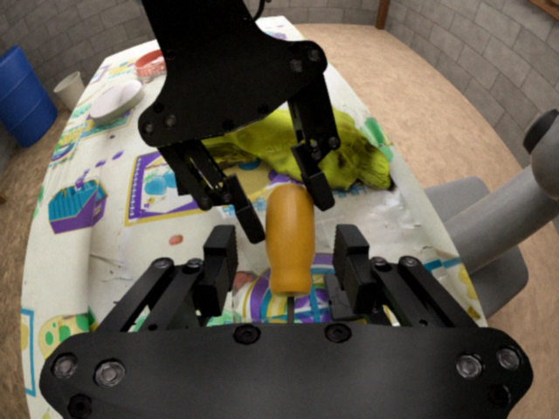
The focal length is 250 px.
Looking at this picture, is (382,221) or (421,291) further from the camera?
(382,221)

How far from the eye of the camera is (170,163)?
0.334ft

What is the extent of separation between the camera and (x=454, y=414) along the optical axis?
2.0 centimetres

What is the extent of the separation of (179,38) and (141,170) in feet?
0.909

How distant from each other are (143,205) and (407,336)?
32.6 cm

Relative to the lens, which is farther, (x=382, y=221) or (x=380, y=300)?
(x=382, y=221)

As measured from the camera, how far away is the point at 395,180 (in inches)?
11.84

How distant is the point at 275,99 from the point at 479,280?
0.778 m

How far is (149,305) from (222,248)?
2.9cm

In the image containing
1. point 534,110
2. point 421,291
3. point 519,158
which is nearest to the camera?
point 421,291

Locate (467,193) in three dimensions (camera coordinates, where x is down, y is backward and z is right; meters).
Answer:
(-0.056, -0.684, 0.653)

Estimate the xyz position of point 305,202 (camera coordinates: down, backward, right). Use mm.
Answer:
(-4, -116, 12)

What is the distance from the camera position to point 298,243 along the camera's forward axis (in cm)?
10.5

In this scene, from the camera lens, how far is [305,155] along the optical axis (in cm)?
11.3

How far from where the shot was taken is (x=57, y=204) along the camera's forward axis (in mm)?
295

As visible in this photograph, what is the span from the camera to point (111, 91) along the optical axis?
0.409 metres

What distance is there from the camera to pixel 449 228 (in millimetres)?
573
